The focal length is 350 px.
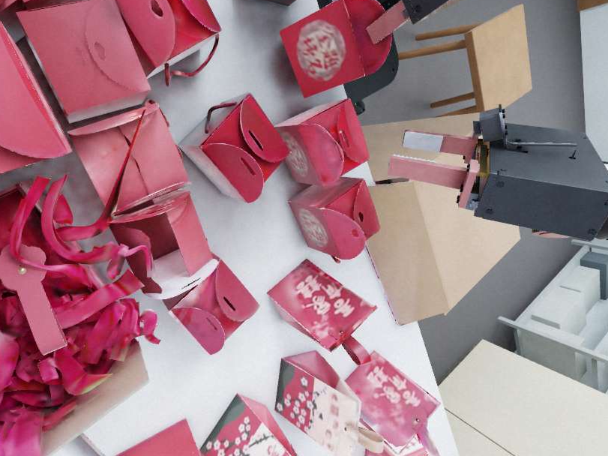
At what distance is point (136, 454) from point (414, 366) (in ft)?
1.960

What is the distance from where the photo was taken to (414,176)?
0.354 meters

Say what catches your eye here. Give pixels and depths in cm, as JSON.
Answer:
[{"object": "red gift box", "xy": [243, 145], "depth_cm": 41.7}, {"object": "red strap", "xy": [44, 325], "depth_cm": 26.9}]

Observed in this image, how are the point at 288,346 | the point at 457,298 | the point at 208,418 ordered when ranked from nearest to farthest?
the point at 208,418, the point at 288,346, the point at 457,298

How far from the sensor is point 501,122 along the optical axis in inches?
12.94

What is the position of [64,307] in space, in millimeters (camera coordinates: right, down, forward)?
(-219, 72, 307)

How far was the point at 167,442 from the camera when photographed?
498 mm

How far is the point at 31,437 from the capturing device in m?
0.284

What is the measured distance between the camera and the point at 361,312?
0.511 metres

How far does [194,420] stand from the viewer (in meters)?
0.540

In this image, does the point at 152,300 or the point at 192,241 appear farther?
the point at 152,300

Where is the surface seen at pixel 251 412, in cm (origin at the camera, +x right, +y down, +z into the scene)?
(-8.3, 28.7, 54.4)

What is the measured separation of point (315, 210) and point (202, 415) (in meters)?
0.369

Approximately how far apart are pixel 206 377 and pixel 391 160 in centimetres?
42.5

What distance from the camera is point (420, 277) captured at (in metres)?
0.777

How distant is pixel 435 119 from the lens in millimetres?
950

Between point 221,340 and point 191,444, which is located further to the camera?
point 191,444

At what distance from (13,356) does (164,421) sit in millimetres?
294
